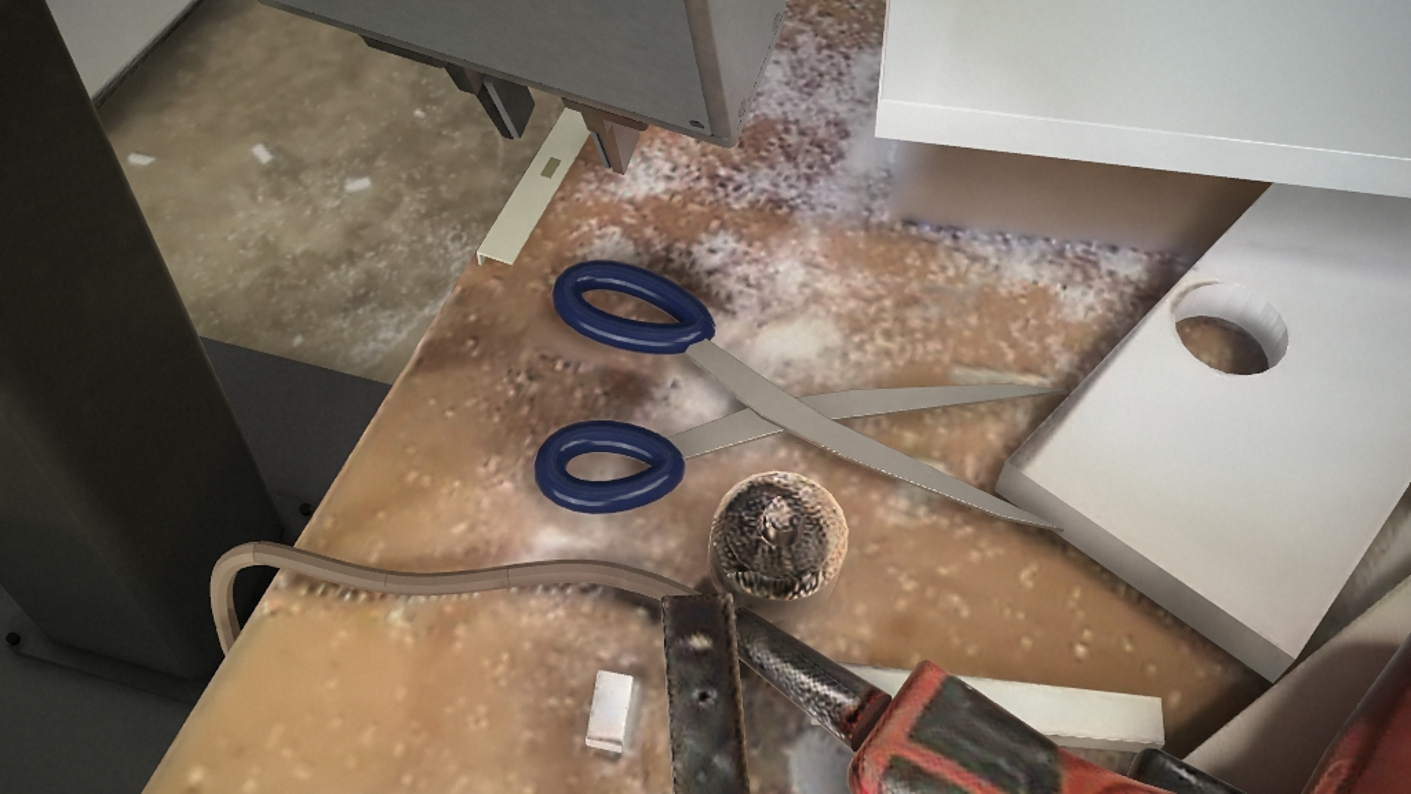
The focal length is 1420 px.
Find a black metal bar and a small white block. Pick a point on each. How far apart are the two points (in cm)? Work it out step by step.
Black metal bar: at (711, 743), depth: about 33.8 cm
Small white block: at (611, 735), depth: about 38.4 cm
Difference in the image plane: about 2.8 cm
Depth difference = 38.4 - 33.8 = 4.6 cm
Distance = sqrt(difference in the image plane^2 + depth difference^2) = sqrt(2.8^2 + 4.6^2) = 5.4 cm
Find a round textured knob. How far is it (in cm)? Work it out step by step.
Pixel: (788, 553)
Edges: (712, 523), (840, 567)
Size in the image = sqrt((840 - 712)^2 + (567 - 523)^2) = 135 px
Actual size: about 3.8 cm
Depth = focal length * actual size / size in the image = 1420 * 3.8 / 135 = 40.0 cm
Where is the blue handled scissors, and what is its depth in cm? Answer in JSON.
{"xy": [773, 416], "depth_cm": 43.8}
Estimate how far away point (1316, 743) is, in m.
0.38
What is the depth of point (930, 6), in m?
0.45
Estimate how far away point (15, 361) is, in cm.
80.1
